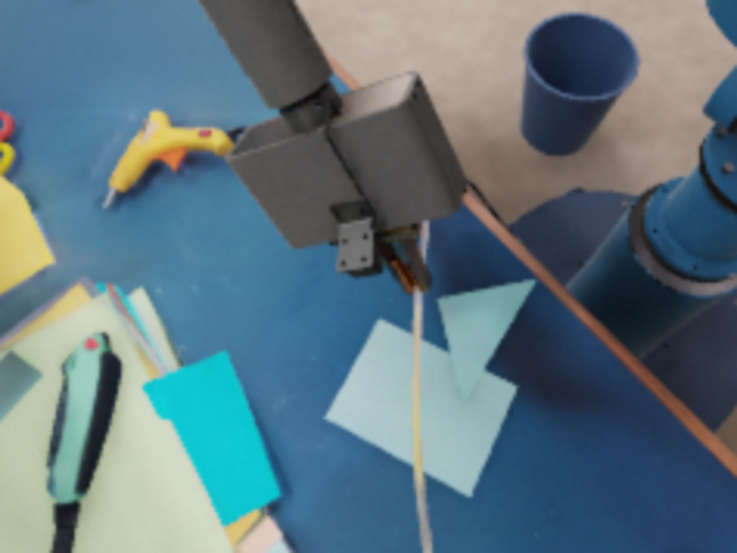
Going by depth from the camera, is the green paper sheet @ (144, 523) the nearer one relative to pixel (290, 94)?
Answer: nope
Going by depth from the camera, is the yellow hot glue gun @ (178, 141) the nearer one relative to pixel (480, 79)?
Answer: yep
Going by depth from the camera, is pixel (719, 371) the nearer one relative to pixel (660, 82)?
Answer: yep
